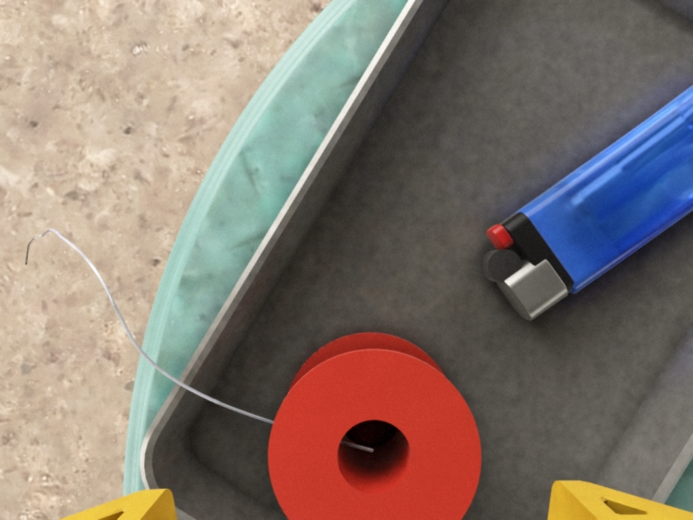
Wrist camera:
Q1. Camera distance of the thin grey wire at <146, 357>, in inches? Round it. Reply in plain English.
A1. The distance between the lens and the thin grey wire at <146, 357> is 5 inches.

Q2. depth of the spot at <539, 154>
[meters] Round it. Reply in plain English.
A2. The spot at <539, 154> lies at roughly 0.13 meters from the camera.

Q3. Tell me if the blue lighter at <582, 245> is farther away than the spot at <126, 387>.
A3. No.

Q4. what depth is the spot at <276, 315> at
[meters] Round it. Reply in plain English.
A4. The camera sees the spot at <276, 315> at a depth of 0.13 meters.

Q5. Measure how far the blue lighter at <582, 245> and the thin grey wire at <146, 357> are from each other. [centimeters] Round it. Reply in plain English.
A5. The real-world distance between the blue lighter at <582, 245> and the thin grey wire at <146, 357> is approximately 11 centimeters.

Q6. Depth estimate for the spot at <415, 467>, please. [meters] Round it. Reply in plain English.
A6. The spot at <415, 467> is at a depth of 0.10 meters.

